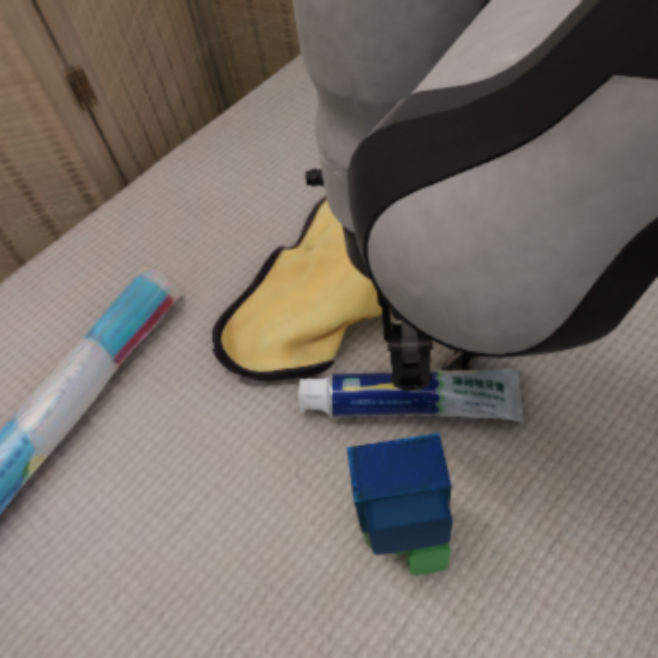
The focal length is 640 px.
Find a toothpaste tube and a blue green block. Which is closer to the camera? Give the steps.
Toothpaste tube: at (352, 401), depth ≈ 55.5 cm
Blue green block: at (417, 518), depth ≈ 39.8 cm
Compare the depths: 39.8 < 55.5
Closer: blue green block
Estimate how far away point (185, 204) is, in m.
0.76
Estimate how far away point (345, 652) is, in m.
0.47
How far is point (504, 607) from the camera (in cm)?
47.8
